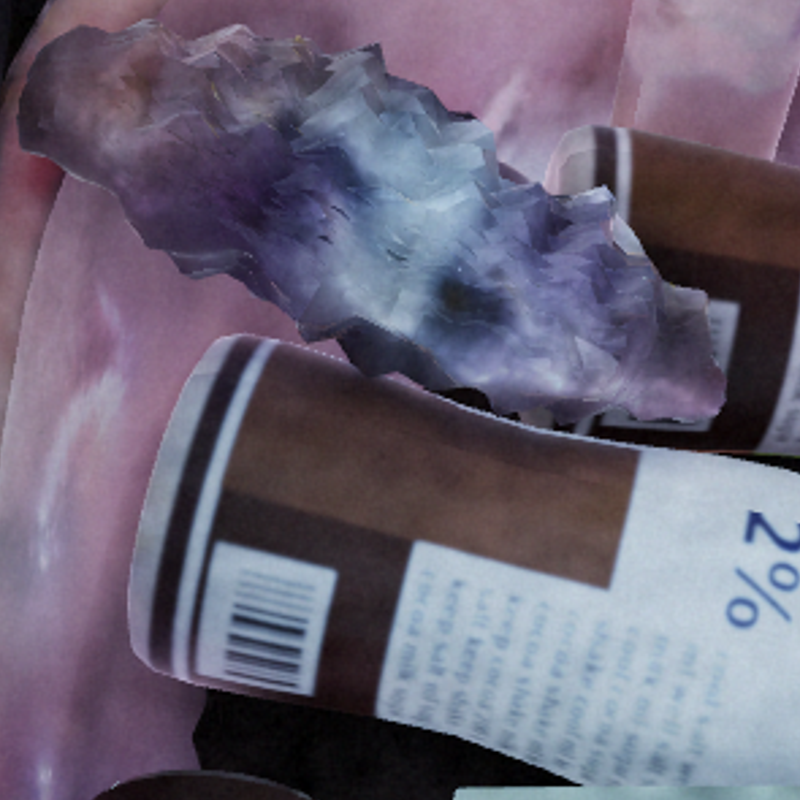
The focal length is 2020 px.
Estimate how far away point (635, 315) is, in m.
0.287
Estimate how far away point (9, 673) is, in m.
0.290
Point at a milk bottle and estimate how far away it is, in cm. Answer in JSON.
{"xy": [600, 619], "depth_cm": 28.1}
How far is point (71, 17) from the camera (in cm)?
30.6
